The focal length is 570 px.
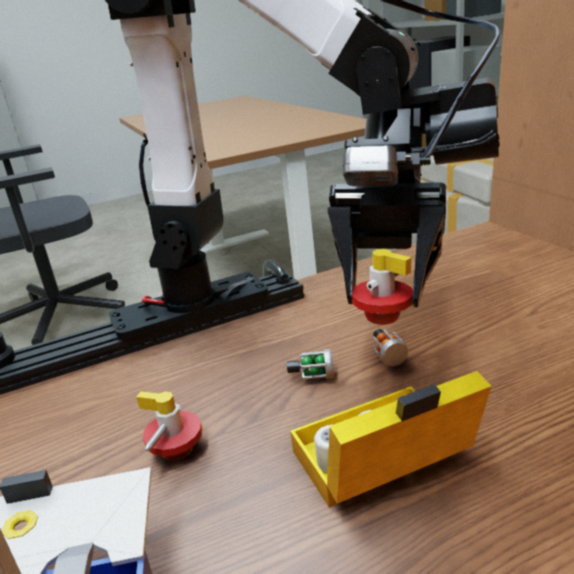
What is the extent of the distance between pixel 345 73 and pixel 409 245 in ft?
0.55

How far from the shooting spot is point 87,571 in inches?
10.13

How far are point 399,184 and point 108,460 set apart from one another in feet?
1.19

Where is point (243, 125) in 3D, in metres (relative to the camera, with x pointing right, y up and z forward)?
(-0.165, 0.613, 2.145)

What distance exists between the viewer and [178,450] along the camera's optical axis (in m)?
0.49

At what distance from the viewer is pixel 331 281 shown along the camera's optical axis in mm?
811

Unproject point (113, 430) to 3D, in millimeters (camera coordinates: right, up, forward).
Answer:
(-172, -142, 560)

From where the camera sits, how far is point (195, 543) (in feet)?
1.40

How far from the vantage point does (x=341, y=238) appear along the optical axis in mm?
490

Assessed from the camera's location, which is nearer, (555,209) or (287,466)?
(287,466)

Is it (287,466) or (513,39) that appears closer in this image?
(287,466)

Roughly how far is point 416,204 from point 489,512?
24.8 centimetres

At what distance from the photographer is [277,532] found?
428mm

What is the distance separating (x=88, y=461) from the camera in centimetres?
52.4

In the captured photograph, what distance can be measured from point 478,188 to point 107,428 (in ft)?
6.73

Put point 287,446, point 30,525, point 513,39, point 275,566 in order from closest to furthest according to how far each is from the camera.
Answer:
1. point 30,525
2. point 275,566
3. point 287,446
4. point 513,39

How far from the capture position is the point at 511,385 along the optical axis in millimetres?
555

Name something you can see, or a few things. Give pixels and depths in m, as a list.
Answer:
- tin [414,447]: 0.419 m
- stopper [389,300]: 0.467 m
- bead basket [392,348]: 0.592 m
